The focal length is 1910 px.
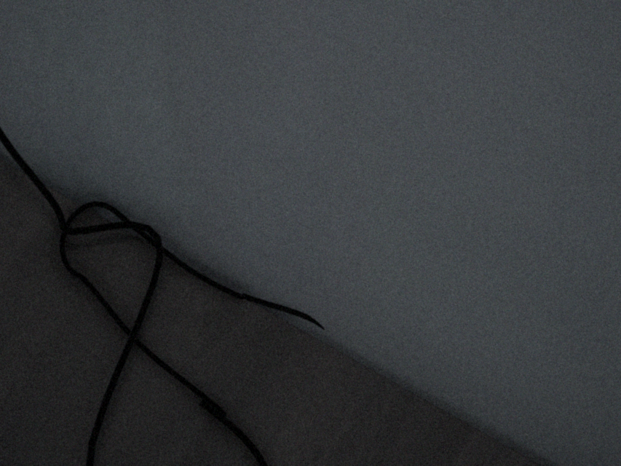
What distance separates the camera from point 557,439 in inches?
43.97

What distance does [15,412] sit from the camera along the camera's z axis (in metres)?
1.107

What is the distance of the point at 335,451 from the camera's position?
3.674 ft

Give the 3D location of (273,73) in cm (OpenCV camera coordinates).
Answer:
(-1.9, -8.2, 99.1)

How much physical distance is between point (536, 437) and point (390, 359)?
0.321 feet

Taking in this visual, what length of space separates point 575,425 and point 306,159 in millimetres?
223

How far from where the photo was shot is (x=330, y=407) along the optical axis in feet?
3.722

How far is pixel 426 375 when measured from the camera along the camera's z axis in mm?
1138

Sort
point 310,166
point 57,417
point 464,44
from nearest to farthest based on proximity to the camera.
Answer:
point 464,44 → point 310,166 → point 57,417

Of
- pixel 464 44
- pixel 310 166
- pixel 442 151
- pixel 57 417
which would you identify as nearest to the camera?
pixel 464 44

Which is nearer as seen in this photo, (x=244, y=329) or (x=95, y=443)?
(x=95, y=443)

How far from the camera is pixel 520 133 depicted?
923 mm

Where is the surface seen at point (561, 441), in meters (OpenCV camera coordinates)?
(0.146, 0.121, 1.116)

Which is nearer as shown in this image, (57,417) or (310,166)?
(310,166)

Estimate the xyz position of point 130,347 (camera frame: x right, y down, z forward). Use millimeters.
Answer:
(-102, 65, 1088)

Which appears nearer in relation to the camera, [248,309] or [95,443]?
[95,443]

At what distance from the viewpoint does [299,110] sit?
39.48 inches

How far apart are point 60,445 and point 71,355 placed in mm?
58

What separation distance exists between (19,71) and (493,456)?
359mm

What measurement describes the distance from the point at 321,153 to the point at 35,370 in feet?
0.759

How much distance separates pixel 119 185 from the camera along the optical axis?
115.7cm

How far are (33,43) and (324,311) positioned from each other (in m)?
0.234

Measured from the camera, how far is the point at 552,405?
1.092 meters
